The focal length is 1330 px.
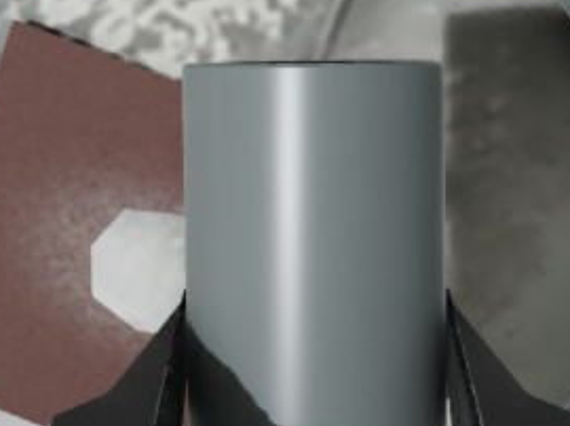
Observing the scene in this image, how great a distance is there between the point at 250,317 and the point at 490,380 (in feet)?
0.093

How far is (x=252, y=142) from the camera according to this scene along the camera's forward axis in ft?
0.503

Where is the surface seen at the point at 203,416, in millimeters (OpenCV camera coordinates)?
(-10, 24, 163)

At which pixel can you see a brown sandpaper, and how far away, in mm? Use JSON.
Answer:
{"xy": [43, 355], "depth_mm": 285}

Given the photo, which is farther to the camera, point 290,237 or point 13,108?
point 13,108

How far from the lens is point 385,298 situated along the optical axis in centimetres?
15.6

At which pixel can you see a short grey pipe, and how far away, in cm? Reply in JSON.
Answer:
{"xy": [353, 382], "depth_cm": 15.5}

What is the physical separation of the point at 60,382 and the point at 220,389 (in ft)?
0.432

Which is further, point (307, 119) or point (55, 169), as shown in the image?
point (55, 169)

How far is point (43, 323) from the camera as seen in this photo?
0.284 m

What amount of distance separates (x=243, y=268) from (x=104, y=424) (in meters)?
0.025

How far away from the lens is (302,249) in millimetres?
153

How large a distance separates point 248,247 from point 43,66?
132mm

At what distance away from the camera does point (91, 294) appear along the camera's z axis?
0.283 metres

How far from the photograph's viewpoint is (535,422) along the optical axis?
0.141 metres

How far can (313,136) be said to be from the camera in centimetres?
15.1

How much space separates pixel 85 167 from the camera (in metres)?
0.279

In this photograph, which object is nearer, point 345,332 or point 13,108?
point 345,332

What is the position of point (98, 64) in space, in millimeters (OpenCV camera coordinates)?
(-38, -31, 273)
